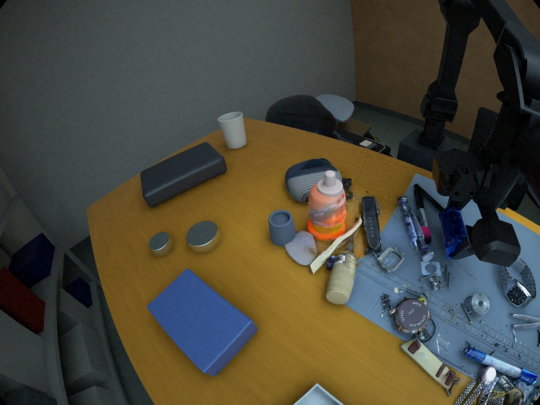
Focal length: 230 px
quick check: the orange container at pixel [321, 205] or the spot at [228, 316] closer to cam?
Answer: the spot at [228, 316]
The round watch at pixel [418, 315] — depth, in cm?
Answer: approx. 20.2 centimetres
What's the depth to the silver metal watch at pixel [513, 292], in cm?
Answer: approx. 16.5 centimetres
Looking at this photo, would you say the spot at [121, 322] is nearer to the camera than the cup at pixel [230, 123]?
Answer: yes
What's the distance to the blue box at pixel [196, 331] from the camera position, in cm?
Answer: approx. 21.5 centimetres
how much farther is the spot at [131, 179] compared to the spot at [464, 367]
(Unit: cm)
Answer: approx. 44.2 centimetres
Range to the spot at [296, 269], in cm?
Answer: approx. 30.1 centimetres
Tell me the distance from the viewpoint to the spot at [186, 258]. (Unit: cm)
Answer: approx. 34.2 centimetres
